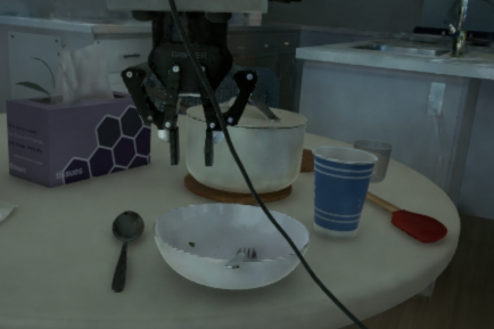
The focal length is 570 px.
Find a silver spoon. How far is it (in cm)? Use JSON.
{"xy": [129, 230], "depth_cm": 74.7}
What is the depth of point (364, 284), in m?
0.666
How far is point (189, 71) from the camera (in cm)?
56.9
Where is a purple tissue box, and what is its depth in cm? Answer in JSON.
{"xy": [110, 122], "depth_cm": 97.8}
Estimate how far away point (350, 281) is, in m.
0.669
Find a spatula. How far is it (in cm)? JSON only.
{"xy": [428, 228], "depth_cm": 83.7}
